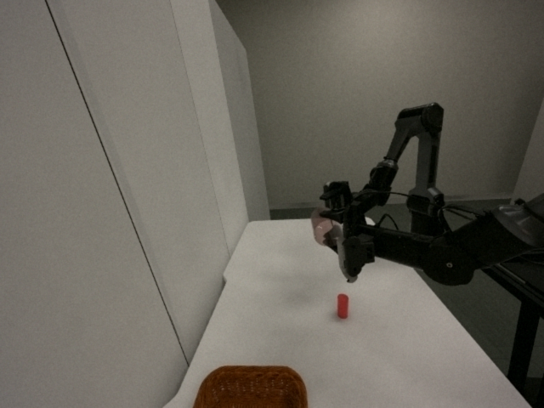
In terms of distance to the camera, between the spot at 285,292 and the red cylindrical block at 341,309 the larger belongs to the spot at 285,292.
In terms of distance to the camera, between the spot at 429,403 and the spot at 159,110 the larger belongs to the spot at 159,110.
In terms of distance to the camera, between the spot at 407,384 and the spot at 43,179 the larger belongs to the spot at 407,384.
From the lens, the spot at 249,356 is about 47 cm away.
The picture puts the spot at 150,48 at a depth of 48 cm.
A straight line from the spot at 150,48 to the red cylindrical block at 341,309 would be 79 cm long.
